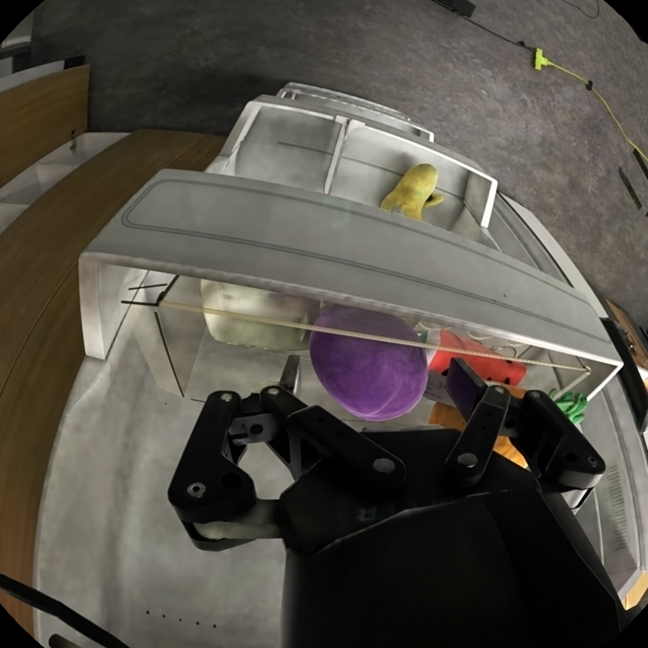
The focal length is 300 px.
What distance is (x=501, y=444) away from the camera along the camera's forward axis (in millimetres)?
153

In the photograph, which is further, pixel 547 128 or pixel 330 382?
pixel 547 128

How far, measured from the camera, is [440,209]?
1.662 ft

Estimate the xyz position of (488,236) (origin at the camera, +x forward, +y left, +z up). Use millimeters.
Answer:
(419, -271, 143)

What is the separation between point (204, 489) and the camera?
6.4 centimetres

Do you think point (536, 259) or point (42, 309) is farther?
point (536, 259)

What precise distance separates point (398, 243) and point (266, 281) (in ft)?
0.259

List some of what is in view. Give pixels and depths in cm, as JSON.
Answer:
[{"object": "yellow plush banana", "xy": [410, 200], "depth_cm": 43.4}]

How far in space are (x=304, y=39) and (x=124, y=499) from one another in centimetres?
141.4

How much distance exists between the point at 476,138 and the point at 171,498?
1.572 meters

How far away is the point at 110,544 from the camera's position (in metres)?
0.136

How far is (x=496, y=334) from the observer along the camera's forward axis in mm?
128

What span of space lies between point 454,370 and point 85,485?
0.795 feet

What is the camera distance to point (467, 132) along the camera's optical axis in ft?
3.480

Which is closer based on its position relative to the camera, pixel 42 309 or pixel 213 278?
pixel 213 278

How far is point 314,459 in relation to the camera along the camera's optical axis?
10.0 cm

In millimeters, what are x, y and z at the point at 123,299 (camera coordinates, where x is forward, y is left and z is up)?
(152, 124, 15)

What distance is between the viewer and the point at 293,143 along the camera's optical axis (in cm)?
42.0
